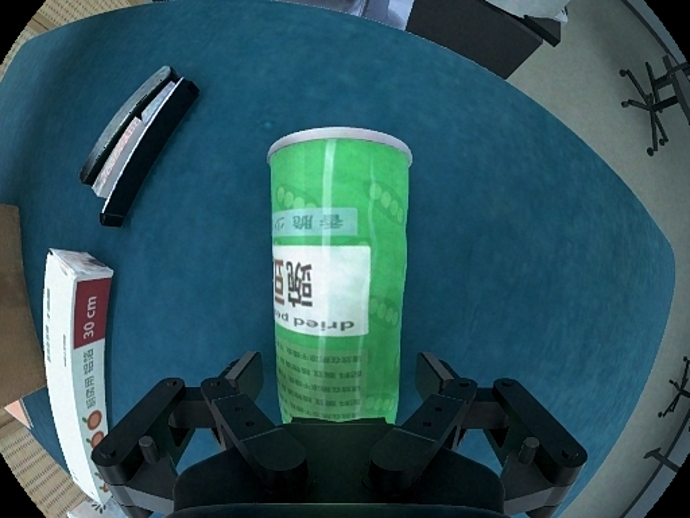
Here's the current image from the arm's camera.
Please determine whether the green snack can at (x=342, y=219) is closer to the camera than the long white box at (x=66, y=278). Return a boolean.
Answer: true
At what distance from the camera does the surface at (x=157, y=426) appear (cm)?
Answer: 6.1
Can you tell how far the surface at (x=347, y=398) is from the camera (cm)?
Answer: 10.3
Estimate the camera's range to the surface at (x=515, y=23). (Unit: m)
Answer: 0.161
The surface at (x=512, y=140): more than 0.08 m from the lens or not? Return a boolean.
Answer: true
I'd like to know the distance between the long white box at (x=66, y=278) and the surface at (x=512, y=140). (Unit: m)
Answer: 0.340
